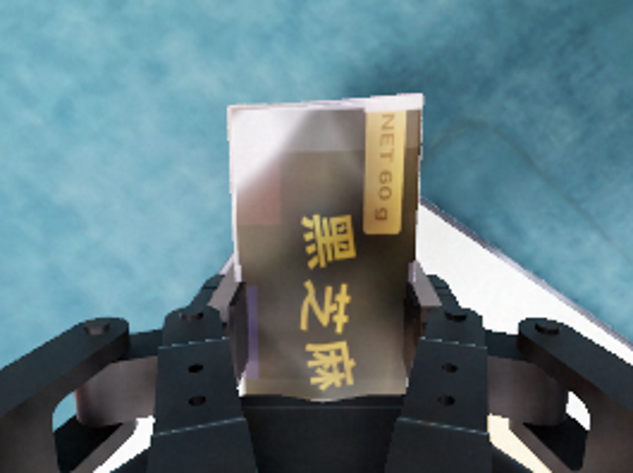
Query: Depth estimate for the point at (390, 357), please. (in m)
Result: Somewhere near 0.14 metres.
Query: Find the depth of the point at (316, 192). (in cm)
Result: I'd say 13 centimetres.
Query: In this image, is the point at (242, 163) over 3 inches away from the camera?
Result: yes
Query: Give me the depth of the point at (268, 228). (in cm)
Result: Somewhere near 13 centimetres.
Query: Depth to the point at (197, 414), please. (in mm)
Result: The camera is 74 millimetres from the point at (197, 414).
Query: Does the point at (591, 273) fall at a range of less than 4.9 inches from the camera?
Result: no
